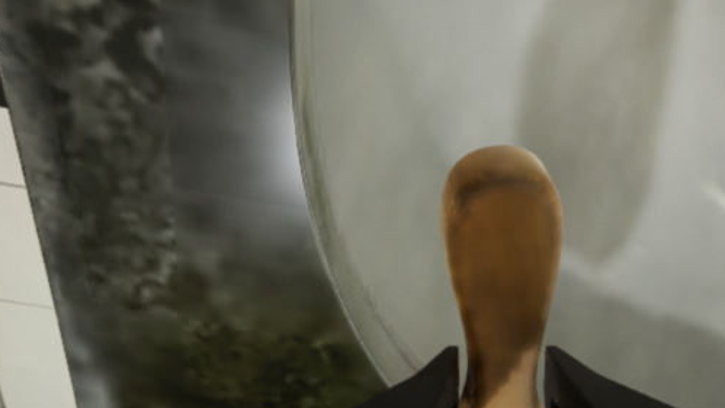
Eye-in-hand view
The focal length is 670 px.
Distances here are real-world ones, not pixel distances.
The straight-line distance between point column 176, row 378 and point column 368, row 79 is 11.6 cm.
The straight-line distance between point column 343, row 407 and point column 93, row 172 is 10.7 cm.
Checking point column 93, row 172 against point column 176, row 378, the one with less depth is point column 93, row 172.
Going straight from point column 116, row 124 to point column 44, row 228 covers 4.4 cm.
